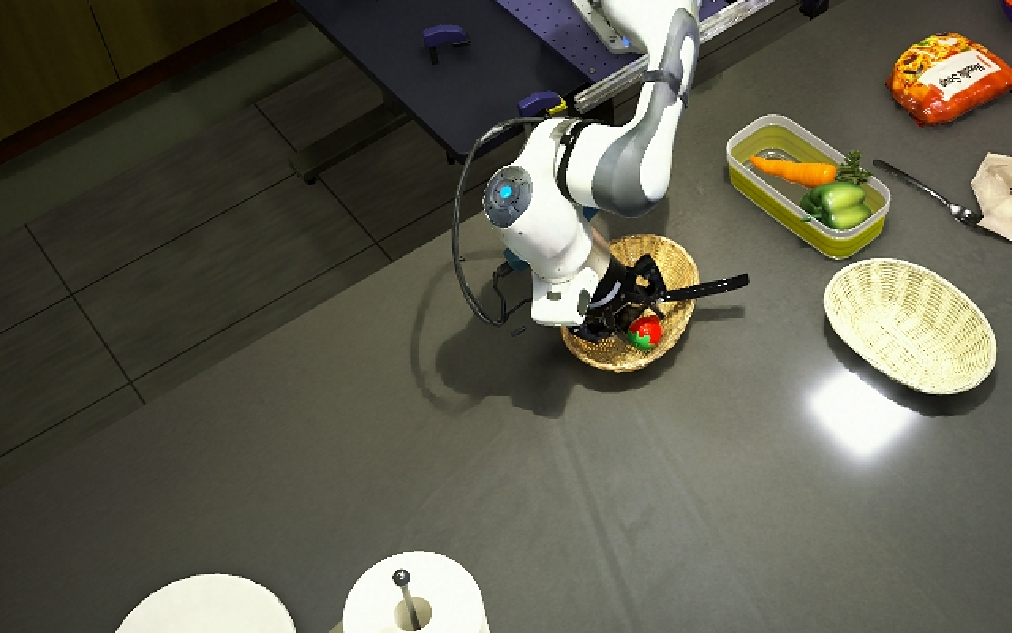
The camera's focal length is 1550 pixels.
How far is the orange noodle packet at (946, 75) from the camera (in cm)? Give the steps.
Actual size ≈ 16.4 cm
Edge pixels: (896, 100), (994, 53)
Size in pixels = √((994 - 896)² + (100 - 53)²) = 109 px
Distance from the camera = focal length × actual size / size in pixels = 1550 × 16.4 / 109 = 233.2 cm
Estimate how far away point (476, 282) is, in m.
2.135
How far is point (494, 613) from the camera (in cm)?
181.8
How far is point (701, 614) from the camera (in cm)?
178.9
